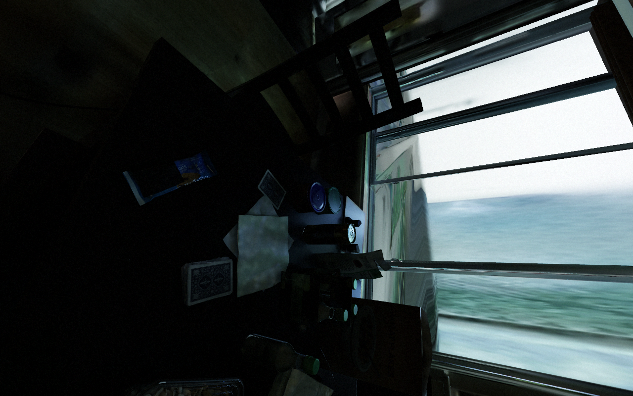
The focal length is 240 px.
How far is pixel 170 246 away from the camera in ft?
1.293

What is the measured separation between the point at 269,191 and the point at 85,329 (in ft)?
1.278

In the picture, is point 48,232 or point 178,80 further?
point 48,232

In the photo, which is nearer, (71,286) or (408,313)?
(71,286)

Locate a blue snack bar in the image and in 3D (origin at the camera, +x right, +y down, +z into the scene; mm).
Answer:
[192,172], at (-214, -44, 422)

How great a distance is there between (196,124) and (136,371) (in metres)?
0.396

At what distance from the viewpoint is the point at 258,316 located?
538mm

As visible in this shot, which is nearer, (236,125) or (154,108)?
(154,108)

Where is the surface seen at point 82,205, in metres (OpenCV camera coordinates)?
(-0.296, 0.010, 0.309)

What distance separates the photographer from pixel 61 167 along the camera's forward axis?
50.9 cm

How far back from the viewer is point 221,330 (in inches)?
18.00

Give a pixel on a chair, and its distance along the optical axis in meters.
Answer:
(361,29), 0.816 meters

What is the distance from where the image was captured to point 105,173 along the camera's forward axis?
0.332 m

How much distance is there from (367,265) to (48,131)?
79.9cm

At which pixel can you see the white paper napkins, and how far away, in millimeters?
(265, 243), 565 millimeters

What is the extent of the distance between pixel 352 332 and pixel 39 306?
0.631 m

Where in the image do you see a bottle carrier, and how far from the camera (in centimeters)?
[297, 297], 56.9 centimeters

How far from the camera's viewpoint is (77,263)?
0.300 meters

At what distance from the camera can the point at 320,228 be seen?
677 millimetres

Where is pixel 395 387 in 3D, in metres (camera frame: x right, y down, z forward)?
(0.184, 0.442, 0.571)

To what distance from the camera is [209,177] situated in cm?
45.5
